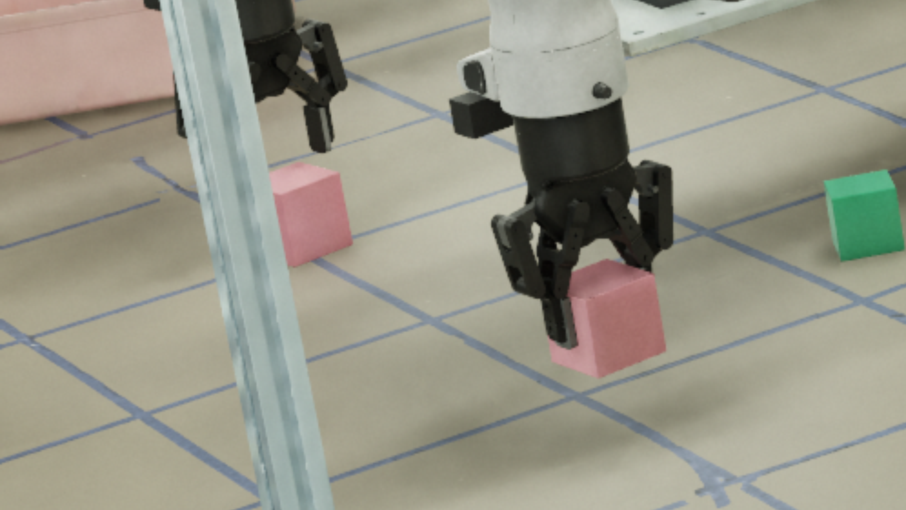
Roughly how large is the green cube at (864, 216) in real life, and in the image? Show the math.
Actual size ≈ 6.5 cm
Edges: (857, 175), (871, 256)
Size in pixels = √((871 − 857)² + (256 − 175)²) = 82 px
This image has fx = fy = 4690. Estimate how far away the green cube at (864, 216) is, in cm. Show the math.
Depth = focal length × actual size ÷ size in pixels = 4690 × 6.5 ÷ 82 = 371.8 cm
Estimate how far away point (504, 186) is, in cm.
382.6
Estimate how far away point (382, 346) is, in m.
3.502
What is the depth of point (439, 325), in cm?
352.7
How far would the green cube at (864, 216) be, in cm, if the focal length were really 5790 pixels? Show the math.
Depth = focal length × actual size ÷ size in pixels = 5790 × 6.5 ÷ 82 = 459.0 cm
